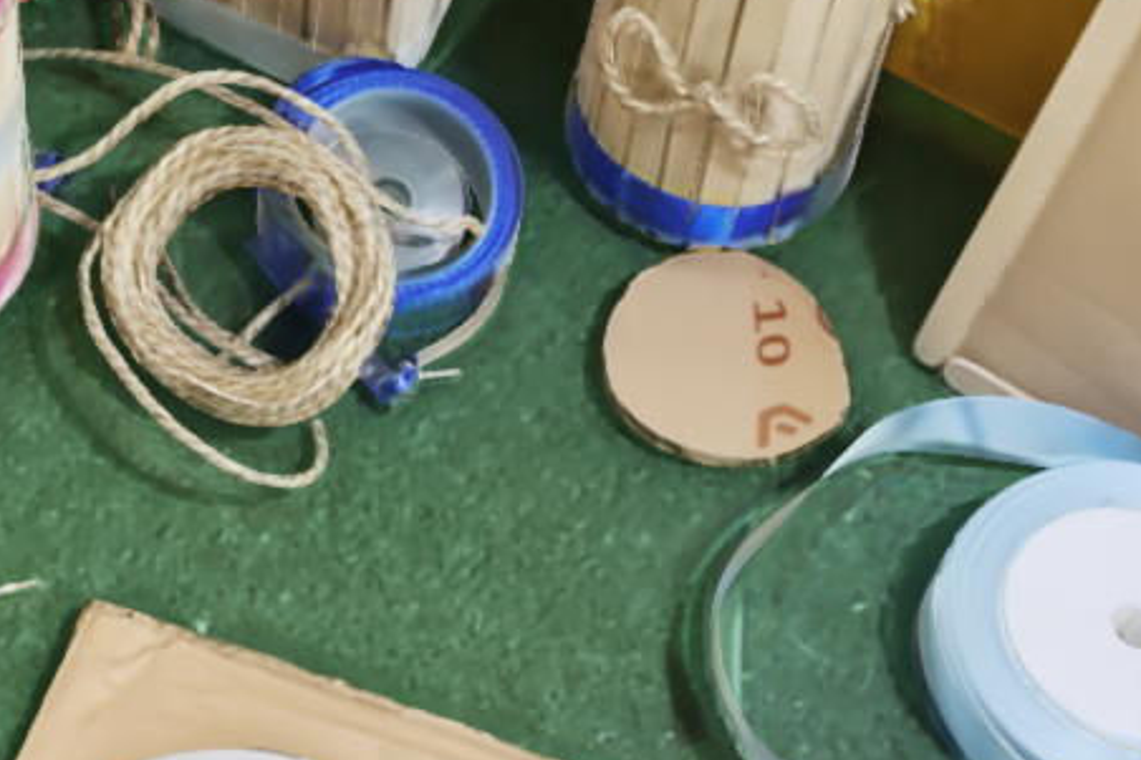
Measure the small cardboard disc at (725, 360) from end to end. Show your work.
Physical size ≈ 5.9 cm
Endpoints: (616, 409), (826, 315)
Size in pixels = √((826 − 616)² + (409 − 315)²) = 230 px
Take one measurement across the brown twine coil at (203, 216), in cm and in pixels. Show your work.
Physical size ≈ 8.1 cm
Endpoints: (106, 360), (290, 89)
Size in pixels = √((290 − 106)² + (360 − 89)²) = 328 px
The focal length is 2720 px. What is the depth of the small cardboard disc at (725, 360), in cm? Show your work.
Depth = focal length × physical size / size in pixels = 2720 × 5.9 / 230 = 69.8 cm
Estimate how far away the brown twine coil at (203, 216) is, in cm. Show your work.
Depth = focal length × physical size / size in pixels = 2720 × 8.1 / 328 = 67.2 cm
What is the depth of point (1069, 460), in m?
0.650
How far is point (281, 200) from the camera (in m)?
0.660
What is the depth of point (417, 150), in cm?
67.8
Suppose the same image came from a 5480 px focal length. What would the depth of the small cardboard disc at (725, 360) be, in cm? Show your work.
Depth = focal length × physical size / size in pixels = 5480 × 5.9 / 230 = 140.6 cm
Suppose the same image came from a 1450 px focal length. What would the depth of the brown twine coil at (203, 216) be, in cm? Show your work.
Depth = focal length × physical size / size in pixels = 1450 × 8.1 / 328 = 35.8 cm
